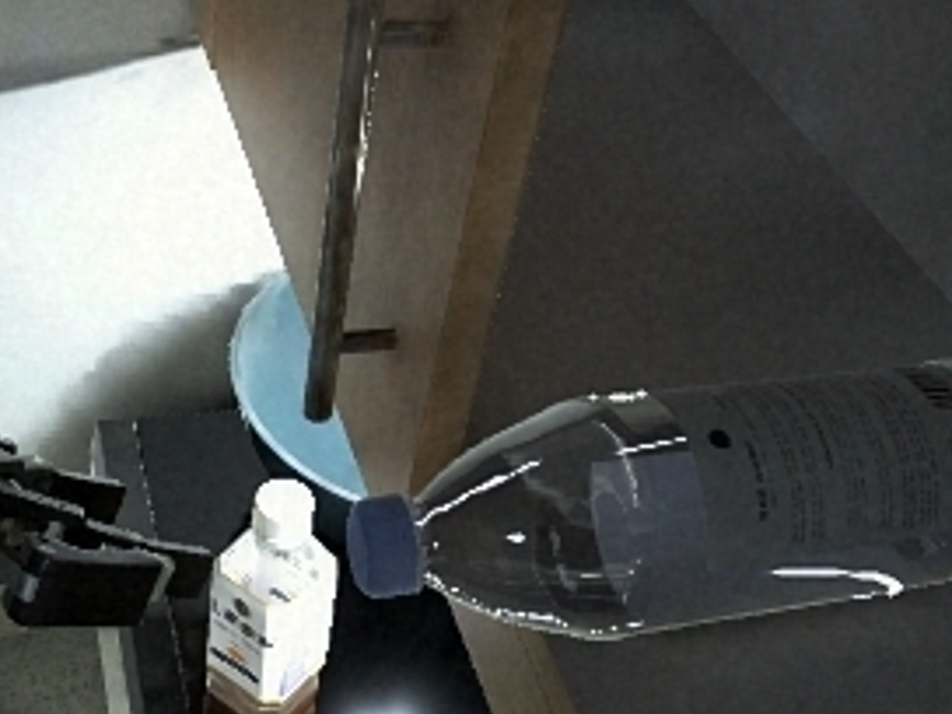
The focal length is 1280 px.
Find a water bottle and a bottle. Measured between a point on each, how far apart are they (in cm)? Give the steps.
Water bottle: pixel (638, 530), depth ≈ 39.3 cm
Bottle: pixel (267, 705), depth ≈ 75.7 cm
Offset in the image plane ≈ 20.3 cm
Depth offset = 75.7 - 39.3 = 36.4 cm
Straight-line distance = √(offset in the image plane² + depth offset²) = √(20.3² + 36.4²) = 41.7 cm
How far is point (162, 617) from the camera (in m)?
0.88
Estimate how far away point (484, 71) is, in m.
0.39
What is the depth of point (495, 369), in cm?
54.3
